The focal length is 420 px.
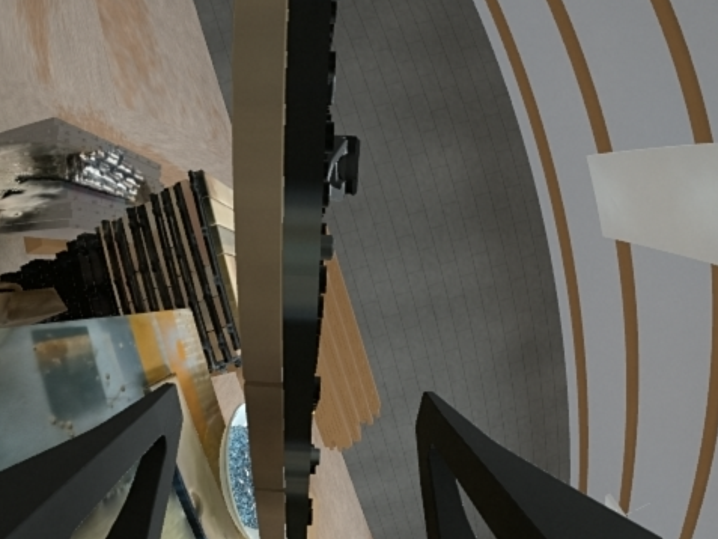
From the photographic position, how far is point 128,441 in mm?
73

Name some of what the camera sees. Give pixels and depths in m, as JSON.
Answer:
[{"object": "white bowl", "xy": [253, 535], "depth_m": 0.481}]

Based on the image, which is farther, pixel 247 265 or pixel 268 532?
pixel 268 532

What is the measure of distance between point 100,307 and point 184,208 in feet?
0.763

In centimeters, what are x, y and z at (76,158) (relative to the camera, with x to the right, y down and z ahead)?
(-74.2, -30.8, 92.3)

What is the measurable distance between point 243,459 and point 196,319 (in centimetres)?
22.2

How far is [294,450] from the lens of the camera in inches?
5.11

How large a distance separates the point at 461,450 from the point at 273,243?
6.3 centimetres

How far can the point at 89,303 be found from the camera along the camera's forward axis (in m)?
0.629

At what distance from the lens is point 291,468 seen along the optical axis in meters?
0.134

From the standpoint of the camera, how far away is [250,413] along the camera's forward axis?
0.122 meters

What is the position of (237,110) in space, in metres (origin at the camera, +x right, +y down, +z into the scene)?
(-0.026, -0.035, 0.086)

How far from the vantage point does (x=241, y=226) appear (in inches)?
3.84

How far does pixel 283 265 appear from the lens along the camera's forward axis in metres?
0.102

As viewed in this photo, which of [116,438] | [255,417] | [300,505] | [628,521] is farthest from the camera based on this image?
[300,505]

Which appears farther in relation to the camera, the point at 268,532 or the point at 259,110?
the point at 268,532

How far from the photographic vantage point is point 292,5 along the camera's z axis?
0.254 feet
